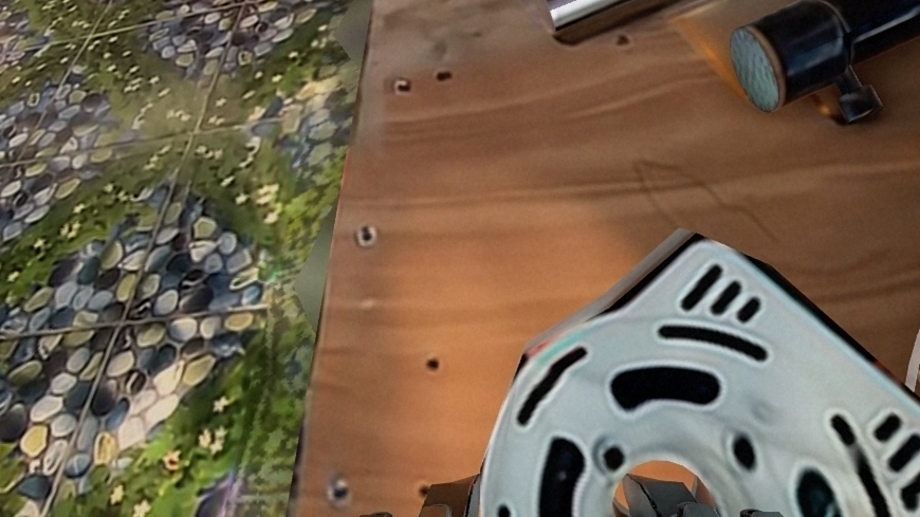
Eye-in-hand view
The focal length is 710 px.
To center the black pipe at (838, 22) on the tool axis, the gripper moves fifteen centimetres right and nineteen centimetres up.
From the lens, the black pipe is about thirty-six centimetres away.
